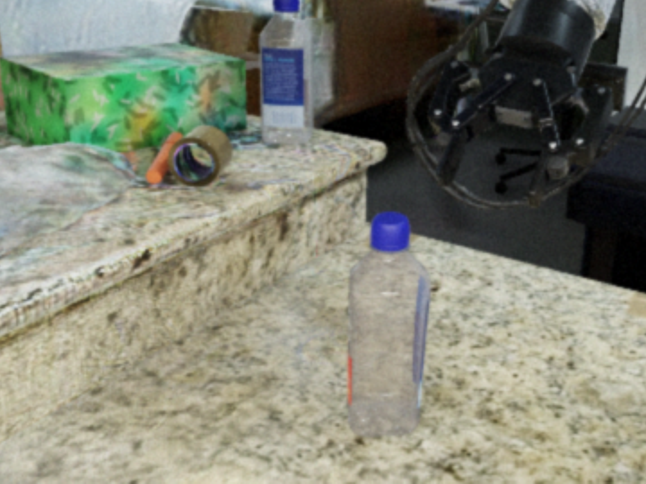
> What width must the gripper clear to close on the water bottle at pixel (x=293, y=47)?
A: 2.0 cm B: 2.9 cm C: 6.3 cm D: 4.3 cm
C
> Planning a pinch grasp on the empty water bottle at pixel (x=386, y=285): how wide is it?
A: 12.2 cm B: 5.9 cm
B
> Which is further off, the empty water bottle at pixel (x=386, y=285) or the translucent packaging?
A: the empty water bottle B: the translucent packaging
B
> How long is the water bottle at pixel (x=293, y=47) please?
A: 9.0 cm B: 15.5 cm
B
> Camera distance of the water bottle at pixel (x=293, y=47)?
A: 44.3 cm B: 20.3 cm C: 97.0 cm D: 9.3 cm
C
> Estimate the distance that separates the translucent packaging at pixel (x=34, y=174) and the empty water bottle at pixel (x=386, y=285).
A: 36.8 cm B: 22.1 cm C: 13.3 cm
A
